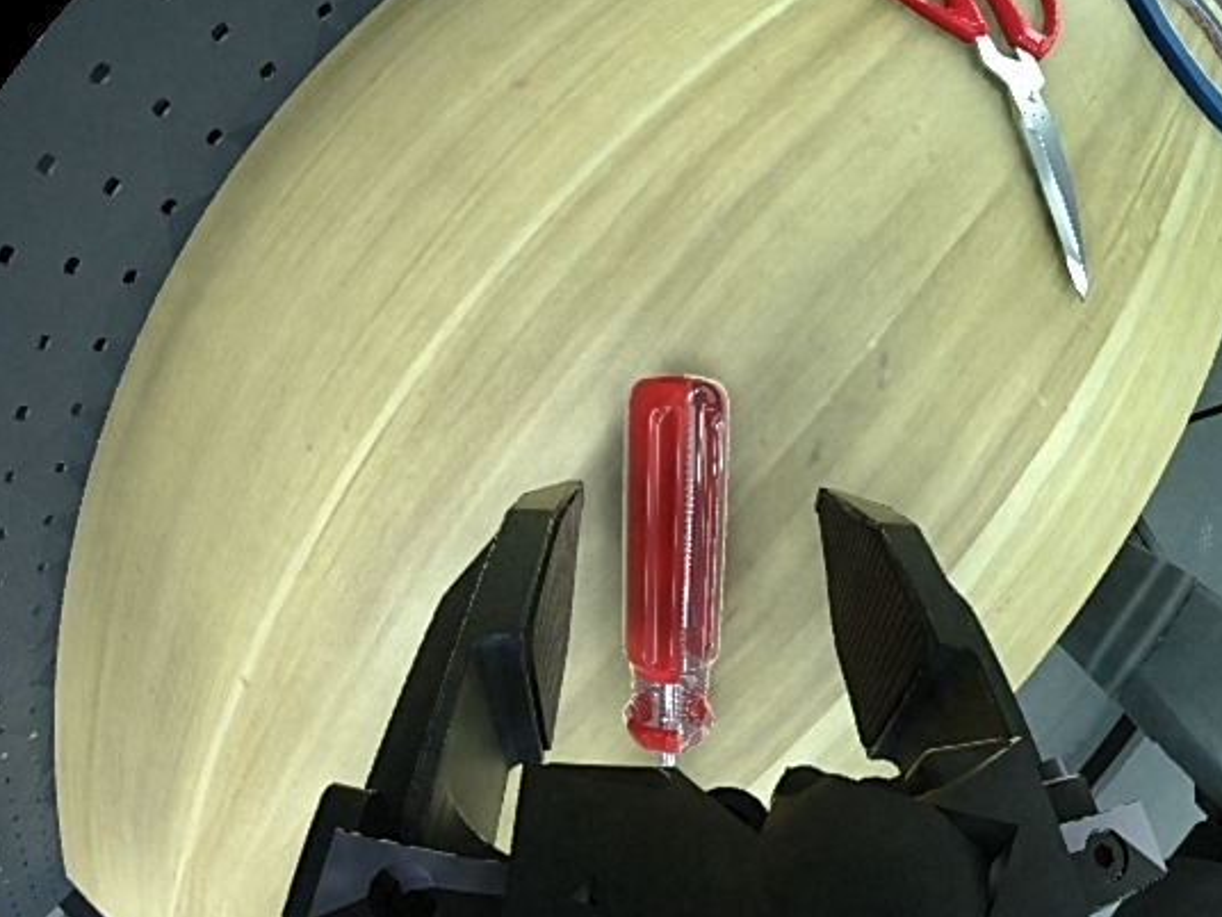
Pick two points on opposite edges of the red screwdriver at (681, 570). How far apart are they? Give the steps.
Real span ≈ 2.1 cm
Edge pixels: (622, 569), (722, 571)
Apparent span = √((722 − 622)² + (571 − 569)²) = 100 px
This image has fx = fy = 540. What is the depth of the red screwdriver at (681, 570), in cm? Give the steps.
Depth = focal length × real span ÷ apparent span = 540 × 2.1 ÷ 100 = 11.3 cm
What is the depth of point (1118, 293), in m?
0.12
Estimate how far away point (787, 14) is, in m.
0.10
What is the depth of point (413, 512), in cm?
12.8
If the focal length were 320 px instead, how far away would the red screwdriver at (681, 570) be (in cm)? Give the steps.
Depth = focal length × real span ÷ apparent span = 320 × 2.1 ÷ 100 = 6.7 cm
